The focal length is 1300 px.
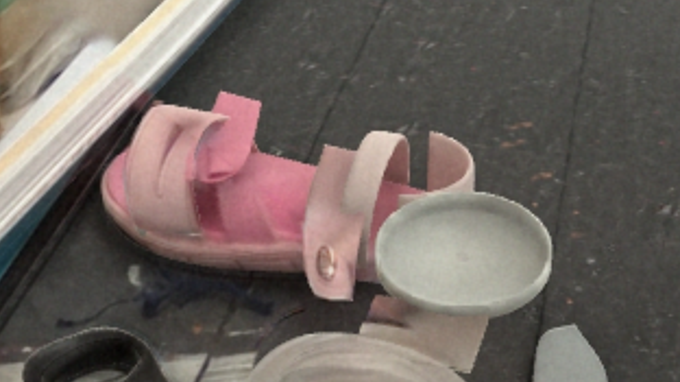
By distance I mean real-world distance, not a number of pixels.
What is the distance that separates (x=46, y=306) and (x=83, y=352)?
4.2 cm

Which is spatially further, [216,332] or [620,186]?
[620,186]

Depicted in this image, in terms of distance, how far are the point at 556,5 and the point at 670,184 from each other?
175 mm

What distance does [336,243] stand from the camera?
44.6cm

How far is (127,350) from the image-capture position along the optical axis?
0.425 meters

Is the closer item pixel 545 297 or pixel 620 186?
pixel 545 297

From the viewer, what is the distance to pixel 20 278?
466mm

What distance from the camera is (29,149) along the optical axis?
490 mm

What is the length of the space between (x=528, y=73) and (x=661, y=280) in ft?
0.545

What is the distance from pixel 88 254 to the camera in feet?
1.590

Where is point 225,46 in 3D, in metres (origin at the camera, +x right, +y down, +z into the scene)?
(-0.056, -0.070, 0.633)

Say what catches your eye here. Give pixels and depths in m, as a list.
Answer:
- long white bar (62, 138): 0.503 m
- pink sandal (181, 199): 0.470 m

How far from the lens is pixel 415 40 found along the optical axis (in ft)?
2.083

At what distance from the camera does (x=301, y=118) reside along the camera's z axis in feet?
1.870

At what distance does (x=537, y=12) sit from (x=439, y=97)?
10.5cm

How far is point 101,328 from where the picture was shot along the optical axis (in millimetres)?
429

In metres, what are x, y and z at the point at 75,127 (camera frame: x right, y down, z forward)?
(-0.104, -0.025, 0.510)
